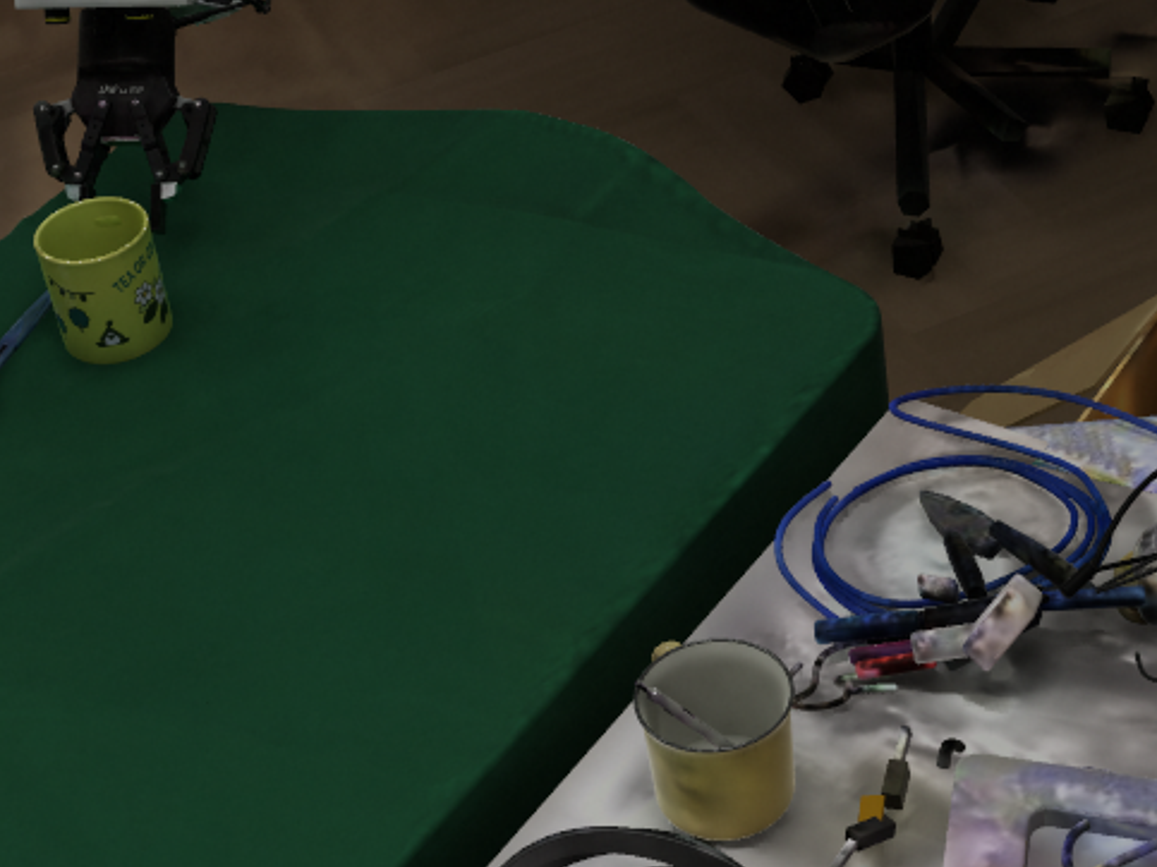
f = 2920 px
the yellow cup at 99,290 grasp width:
8 centimeters
the yellow cup at 99,290 real-world length:
12 centimeters
